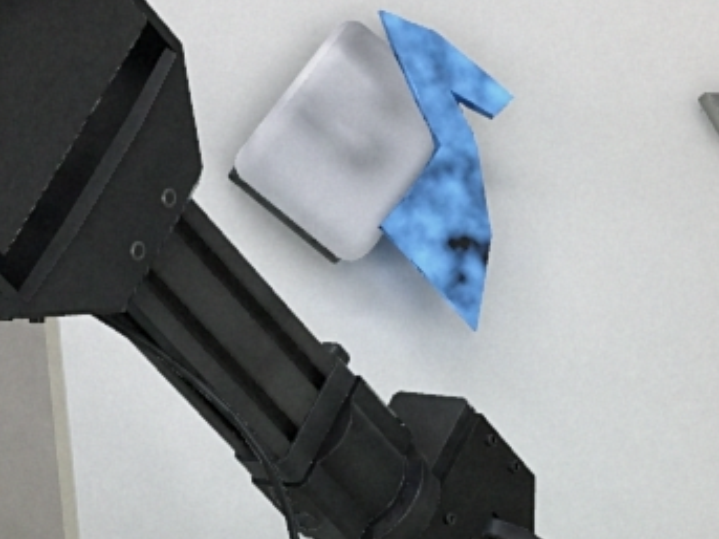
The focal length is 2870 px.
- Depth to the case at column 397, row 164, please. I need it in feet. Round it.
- Around 4 ft.
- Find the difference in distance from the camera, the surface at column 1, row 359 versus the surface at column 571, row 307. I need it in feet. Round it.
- Looks like 2 ft.
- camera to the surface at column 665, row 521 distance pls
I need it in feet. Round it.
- About 4 ft.
